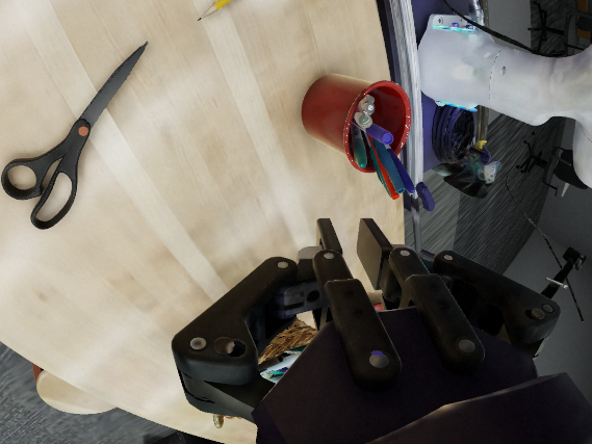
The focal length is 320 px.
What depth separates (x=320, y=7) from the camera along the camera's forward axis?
26.6 centimetres

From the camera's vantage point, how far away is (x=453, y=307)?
0.085 meters

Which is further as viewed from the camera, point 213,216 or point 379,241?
point 213,216

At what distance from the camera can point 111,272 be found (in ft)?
0.950

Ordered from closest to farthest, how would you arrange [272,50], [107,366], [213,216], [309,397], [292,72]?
[309,397], [272,50], [292,72], [213,216], [107,366]

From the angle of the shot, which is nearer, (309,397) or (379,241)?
(309,397)

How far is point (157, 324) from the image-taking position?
1.178ft

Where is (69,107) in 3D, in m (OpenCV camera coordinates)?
(-0.181, -0.090, 0.194)

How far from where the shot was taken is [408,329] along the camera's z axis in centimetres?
8.7

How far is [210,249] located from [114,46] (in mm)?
233

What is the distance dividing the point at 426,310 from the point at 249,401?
56 millimetres

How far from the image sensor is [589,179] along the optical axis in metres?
0.336

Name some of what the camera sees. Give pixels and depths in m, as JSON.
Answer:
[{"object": "black handled scissors", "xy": [40, 164], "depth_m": 0.192}]

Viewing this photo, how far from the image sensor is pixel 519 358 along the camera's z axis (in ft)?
0.233

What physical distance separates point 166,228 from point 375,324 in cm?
26.9

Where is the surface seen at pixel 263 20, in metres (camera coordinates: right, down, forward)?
(-0.027, -0.183, 0.245)

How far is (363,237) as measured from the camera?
6.29 inches

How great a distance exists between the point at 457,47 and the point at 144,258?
0.544 m
